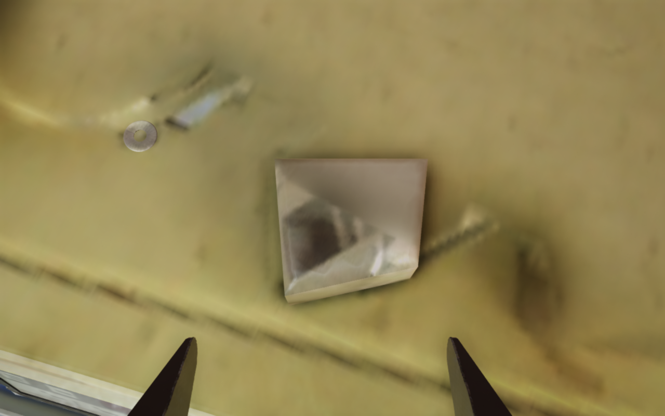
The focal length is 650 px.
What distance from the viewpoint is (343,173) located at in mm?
174

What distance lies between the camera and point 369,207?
0.172 m

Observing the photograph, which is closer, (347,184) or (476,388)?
(476,388)

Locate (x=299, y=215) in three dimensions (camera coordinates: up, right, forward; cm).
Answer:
(-0.2, -0.9, 17.1)

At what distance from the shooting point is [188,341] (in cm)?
14.4

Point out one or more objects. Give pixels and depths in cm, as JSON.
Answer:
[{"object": "metal block", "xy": [361, 210], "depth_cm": 17.1}]

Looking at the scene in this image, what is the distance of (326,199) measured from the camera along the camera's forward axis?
0.172 meters

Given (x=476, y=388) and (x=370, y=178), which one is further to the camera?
(x=370, y=178)

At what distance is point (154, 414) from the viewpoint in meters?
0.122

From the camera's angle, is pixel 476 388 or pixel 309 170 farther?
pixel 309 170

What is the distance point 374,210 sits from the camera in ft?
0.563

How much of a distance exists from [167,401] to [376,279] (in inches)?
2.73

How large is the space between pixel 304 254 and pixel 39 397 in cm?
21.1

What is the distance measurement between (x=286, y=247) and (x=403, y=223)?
3.1cm

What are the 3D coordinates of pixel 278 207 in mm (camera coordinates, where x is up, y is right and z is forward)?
(0, -14, 175)

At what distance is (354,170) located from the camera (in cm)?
17.5

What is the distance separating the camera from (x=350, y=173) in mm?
174
